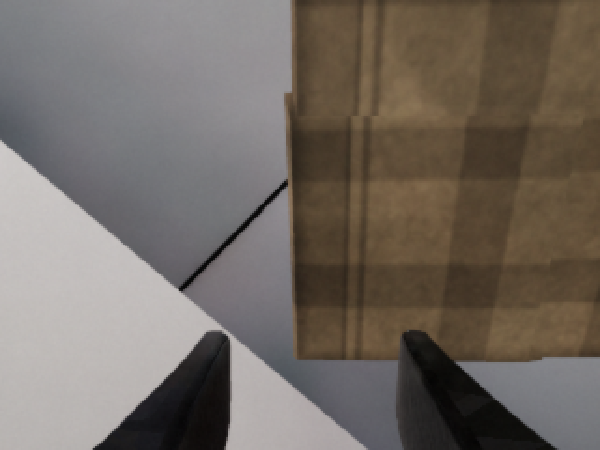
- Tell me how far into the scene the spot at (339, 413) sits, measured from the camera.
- 55.2 cm
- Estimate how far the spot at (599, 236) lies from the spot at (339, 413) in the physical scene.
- 46.4 cm
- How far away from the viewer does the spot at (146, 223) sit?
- 50.6 cm
